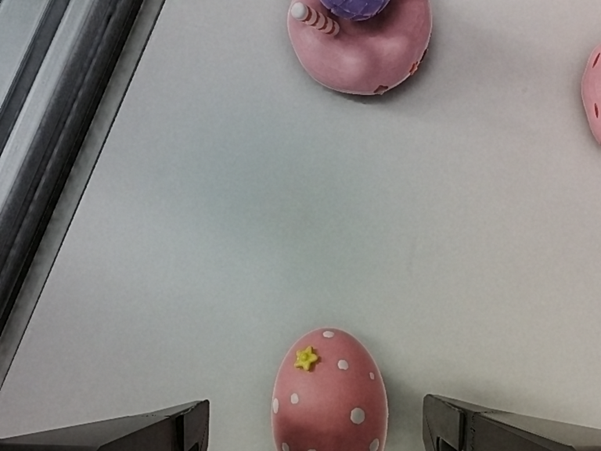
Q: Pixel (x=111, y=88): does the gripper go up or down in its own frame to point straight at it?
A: Move up.
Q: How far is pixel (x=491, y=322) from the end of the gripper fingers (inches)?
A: Approximately 4 inches.
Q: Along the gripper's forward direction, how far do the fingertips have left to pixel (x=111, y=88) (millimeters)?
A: Still 111 millimeters.
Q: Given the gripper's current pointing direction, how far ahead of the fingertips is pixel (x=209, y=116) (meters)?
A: Pixel (x=209, y=116) is 0.09 meters ahead.
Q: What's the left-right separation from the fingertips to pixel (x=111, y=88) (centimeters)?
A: Approximately 10 centimeters to the left.
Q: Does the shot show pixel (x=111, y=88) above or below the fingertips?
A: Pixel (x=111, y=88) appears above the fingertips in the shot.
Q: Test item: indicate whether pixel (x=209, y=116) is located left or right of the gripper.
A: Easy: left.
